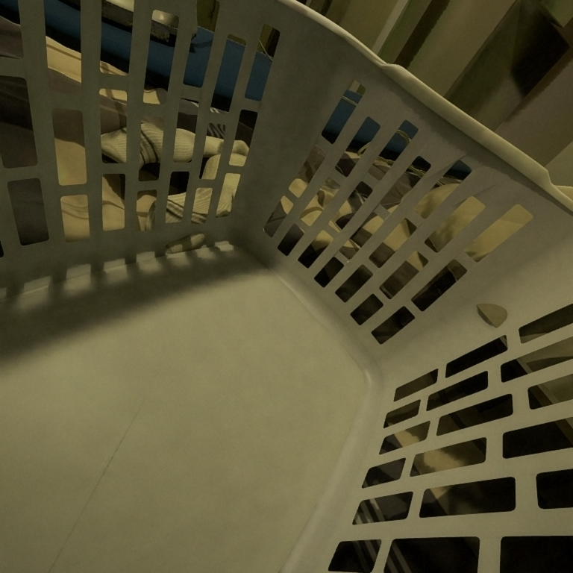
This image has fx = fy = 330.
> Depth-wise, point [440, 351] or point [222, 549]: which comes first?
Point [222, 549]
> How much farther off is point [515, 265] than point [80, 508]? Measure in millimeters.
94mm
> what is distance of the white laundry basket at [109, 434] to the camera
Measure in millimeters.
237mm
> Give the depth of point [397, 368] relative to the camera. Measure in millimeters.
371mm
> Compute the depth of point [91, 165] in camera coordinates. Measure in millimeters.
267mm
> What's the z-distance of point [236, 503] from the camera? Measure in millimeters.
245mm
> Please give distance of point [440, 351] from the white laundry basket at [109, 434]. Measure in millimeters.
303mm
